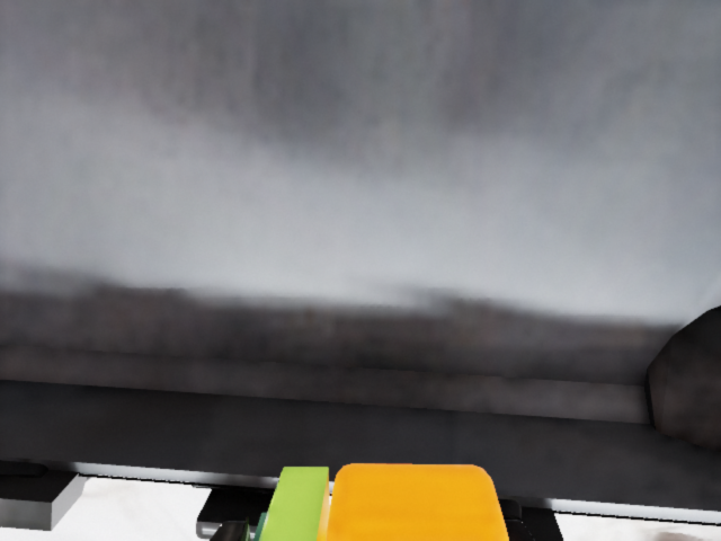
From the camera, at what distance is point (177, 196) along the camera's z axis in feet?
0.616

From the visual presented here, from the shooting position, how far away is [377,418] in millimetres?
184

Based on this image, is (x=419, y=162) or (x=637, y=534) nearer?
(x=419, y=162)

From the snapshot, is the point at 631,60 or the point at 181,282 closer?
the point at 631,60

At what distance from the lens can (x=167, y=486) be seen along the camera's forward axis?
224 millimetres

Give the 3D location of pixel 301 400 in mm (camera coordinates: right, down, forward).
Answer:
(-20, 44, 194)

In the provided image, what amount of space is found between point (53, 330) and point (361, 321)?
0.361 ft

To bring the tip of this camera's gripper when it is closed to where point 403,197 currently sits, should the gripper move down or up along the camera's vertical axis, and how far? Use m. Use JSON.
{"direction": "up", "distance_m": 0.070}

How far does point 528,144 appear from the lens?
0.576ft

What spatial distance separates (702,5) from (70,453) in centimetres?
21.8

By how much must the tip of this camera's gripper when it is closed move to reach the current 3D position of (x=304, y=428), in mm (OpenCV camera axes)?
(-19, 2, 80)

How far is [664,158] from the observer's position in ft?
0.570

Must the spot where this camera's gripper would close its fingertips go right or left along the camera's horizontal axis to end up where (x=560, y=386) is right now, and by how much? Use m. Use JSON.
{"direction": "right", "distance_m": 0.066}

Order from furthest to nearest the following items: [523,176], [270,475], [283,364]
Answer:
[283,364] > [523,176] > [270,475]

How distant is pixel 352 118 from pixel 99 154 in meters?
0.083

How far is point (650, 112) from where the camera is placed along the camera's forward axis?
0.171 meters

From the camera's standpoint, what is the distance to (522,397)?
0.633 feet

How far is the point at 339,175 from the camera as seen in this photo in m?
0.182

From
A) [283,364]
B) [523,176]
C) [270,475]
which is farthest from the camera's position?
[283,364]

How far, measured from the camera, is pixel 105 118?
183 mm

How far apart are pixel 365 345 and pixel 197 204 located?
0.240 feet

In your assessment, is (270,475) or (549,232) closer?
(270,475)

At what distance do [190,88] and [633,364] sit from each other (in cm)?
17.0

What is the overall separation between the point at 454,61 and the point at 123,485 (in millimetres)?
198

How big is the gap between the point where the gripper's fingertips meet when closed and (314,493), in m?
0.016

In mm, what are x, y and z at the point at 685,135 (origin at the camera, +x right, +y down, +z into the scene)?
(97, -40, 172)

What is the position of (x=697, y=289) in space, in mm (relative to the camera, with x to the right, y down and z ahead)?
(108, 6, 184)
